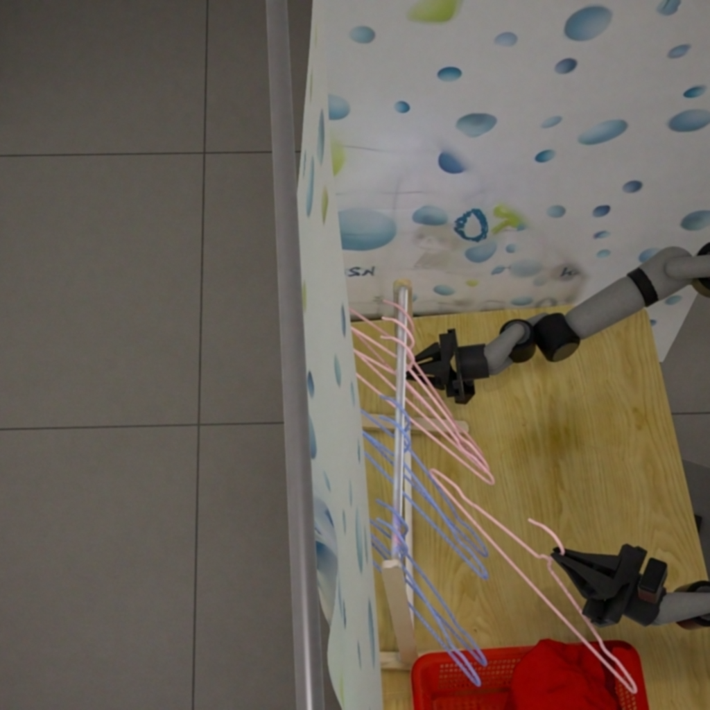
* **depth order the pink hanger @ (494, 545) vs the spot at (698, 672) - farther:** The spot at (698, 672).
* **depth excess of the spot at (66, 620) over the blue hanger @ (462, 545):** 0.96 meters.
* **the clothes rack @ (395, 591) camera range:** 1.71 meters.
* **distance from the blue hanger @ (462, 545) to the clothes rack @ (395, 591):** 0.16 meters.
